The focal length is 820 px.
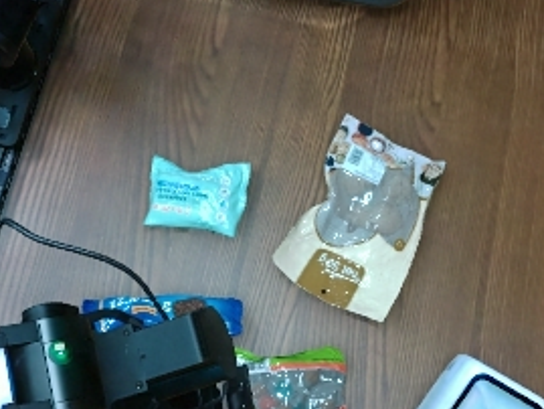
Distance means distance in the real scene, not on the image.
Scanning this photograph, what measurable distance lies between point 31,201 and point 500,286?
56.6 centimetres

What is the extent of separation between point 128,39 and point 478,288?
53.3 cm

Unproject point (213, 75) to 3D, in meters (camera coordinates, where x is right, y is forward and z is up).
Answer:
(-0.074, 1.046, 0.160)

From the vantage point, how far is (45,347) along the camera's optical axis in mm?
537

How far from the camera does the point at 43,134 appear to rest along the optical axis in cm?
101.9

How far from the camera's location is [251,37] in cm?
106.4

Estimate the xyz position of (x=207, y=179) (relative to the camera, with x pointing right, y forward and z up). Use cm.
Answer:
(-7.6, 97.2, 2.9)

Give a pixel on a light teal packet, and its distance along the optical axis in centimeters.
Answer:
(172, 195), 96.4 centimeters

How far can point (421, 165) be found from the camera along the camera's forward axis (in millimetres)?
993

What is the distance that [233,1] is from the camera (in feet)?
3.55

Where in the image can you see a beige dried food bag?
[371, 250]

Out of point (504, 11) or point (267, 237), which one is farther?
point (504, 11)

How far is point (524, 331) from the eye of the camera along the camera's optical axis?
939 millimetres

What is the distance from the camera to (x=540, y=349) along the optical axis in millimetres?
932

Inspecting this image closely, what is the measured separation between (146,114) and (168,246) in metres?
0.17

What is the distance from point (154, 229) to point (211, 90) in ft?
0.63

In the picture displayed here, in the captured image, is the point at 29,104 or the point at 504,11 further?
the point at 504,11

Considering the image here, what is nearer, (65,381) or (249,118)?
(65,381)

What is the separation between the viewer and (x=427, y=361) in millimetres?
927
